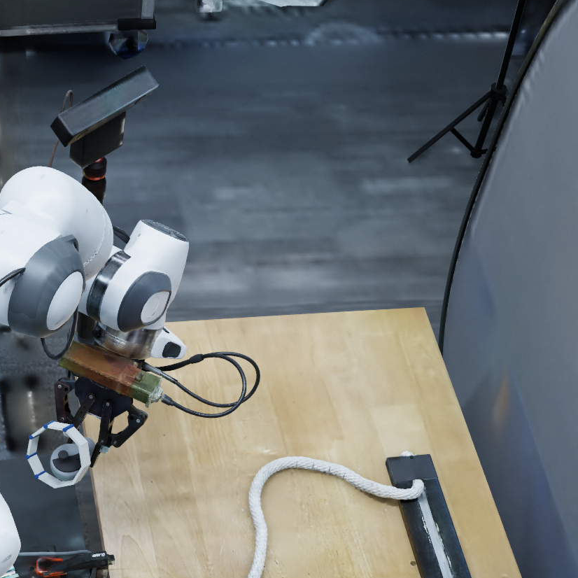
[request] Does the hand controller near [75, 462] have a width larger than 0.2 metres?
[1] No
[2] Yes
[reply] 1
[request] Work out how far the white rope near [280, 464] is from the camera's viewpoint.
[1] 5.21 metres
[2] 2.48 metres
[3] 10.96 metres
[reply] 2
[request] Checking: how far is the hand controller near [75, 462] from the white rope near [280, 464]?
[1] 0.20 metres
[2] 0.10 metres
[3] 0.05 metres
[4] 0.39 metres
[reply] 4
[request] Tell me the distance from the viewpoint to the hand controller near [75, 462].
[1] 10.37 metres
[2] 2.23 metres
[3] 4.81 metres
[reply] 2
